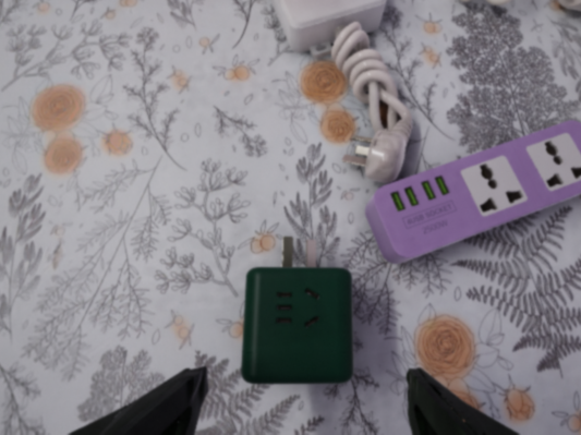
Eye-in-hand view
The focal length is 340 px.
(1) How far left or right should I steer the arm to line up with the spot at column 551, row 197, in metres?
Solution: right 0.157 metres
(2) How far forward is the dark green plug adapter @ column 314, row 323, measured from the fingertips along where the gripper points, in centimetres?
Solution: ~3.4 centimetres
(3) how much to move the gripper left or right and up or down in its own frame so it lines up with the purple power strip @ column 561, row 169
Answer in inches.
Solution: right 6.6 inches / up 2.8 inches
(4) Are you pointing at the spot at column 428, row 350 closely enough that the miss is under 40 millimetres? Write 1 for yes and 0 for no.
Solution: 0
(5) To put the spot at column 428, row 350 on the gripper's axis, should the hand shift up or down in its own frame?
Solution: down
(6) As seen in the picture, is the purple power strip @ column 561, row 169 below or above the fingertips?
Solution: above
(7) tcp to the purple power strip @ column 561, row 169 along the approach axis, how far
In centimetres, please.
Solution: ~10.9 centimetres
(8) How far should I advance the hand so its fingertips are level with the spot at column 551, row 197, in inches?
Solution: ~3.9 inches
